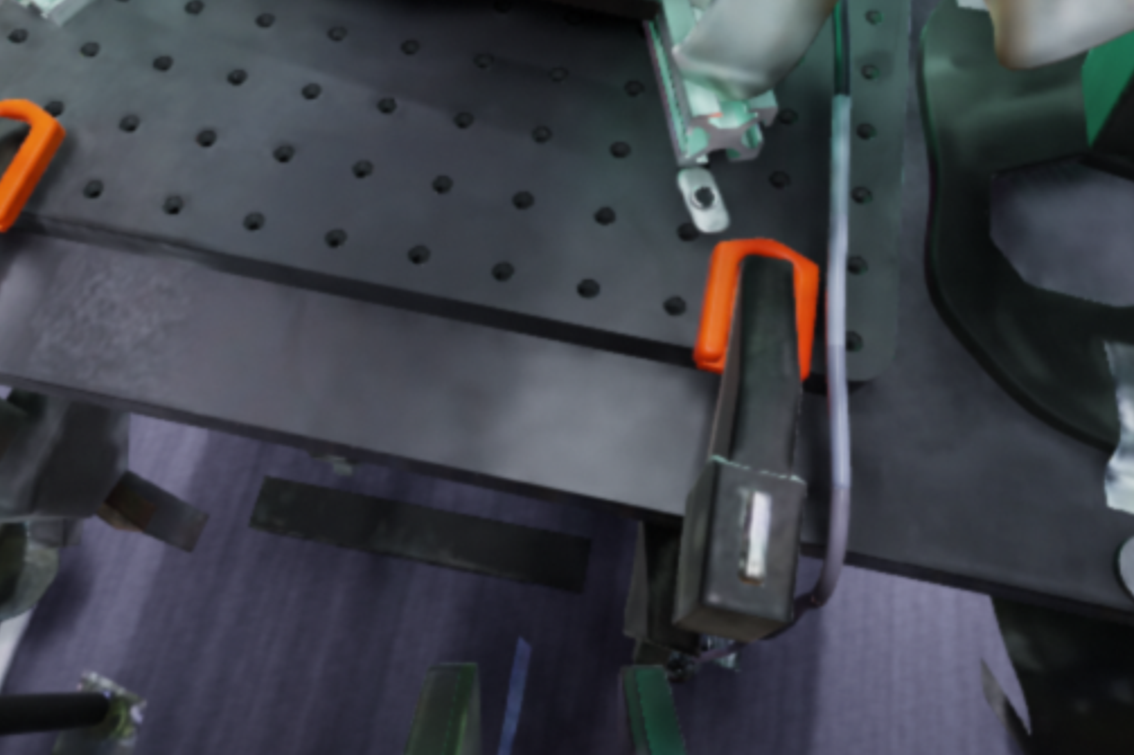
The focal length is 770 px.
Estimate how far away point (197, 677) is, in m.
0.959
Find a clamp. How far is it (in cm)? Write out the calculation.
Pixel: (754, 294)
Opposite edges: (706, 635), (750, 238)
Size in pixels = sqrt((750 - 706)^2 + (635 - 238)^2) = 399 px
Physical size: about 10.7 cm
Distance from the camera = focal length * physical size / size in pixels = 770 * 10.7 / 399 = 20.6 cm
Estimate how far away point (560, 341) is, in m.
0.229
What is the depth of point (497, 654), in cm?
97.9
